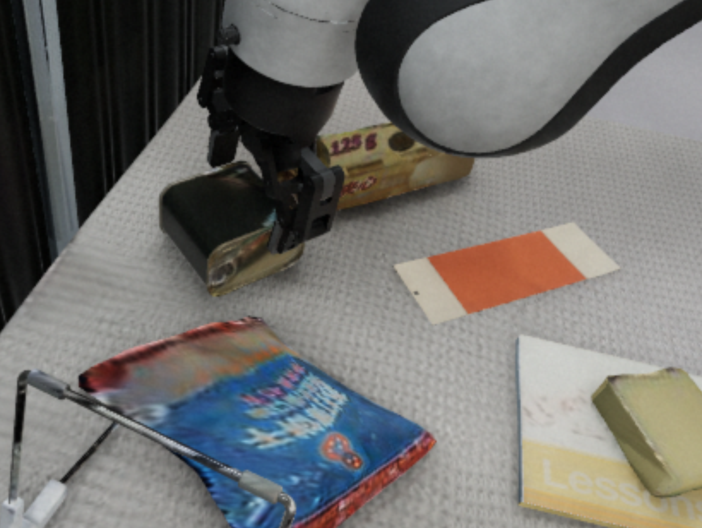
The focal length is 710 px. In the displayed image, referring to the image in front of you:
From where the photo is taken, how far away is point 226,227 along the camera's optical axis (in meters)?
0.541

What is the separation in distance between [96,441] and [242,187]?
0.747 ft

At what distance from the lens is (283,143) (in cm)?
45.9

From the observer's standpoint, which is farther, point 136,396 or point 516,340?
point 516,340

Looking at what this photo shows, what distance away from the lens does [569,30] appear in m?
0.257

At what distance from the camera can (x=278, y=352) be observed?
0.515 m

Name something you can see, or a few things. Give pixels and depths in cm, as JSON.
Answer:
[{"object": "orange strip", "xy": [439, 297], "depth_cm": 60.2}]

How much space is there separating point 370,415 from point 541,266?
0.251m

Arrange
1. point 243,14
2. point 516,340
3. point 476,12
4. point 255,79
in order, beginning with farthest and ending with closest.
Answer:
point 516,340 → point 255,79 → point 243,14 → point 476,12

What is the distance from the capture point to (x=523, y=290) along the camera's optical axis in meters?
0.625

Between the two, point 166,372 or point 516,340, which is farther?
point 516,340

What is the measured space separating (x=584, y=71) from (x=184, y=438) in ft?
1.072

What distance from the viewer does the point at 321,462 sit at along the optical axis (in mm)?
445

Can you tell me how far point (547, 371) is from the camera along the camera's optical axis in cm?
55.6

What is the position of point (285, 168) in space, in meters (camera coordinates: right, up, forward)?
(-0.044, 0.063, 0.473)

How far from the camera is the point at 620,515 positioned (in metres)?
0.478

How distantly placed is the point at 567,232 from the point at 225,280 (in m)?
0.341

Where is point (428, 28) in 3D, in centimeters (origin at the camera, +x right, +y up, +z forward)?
(2.9, 8.8, 26.5)
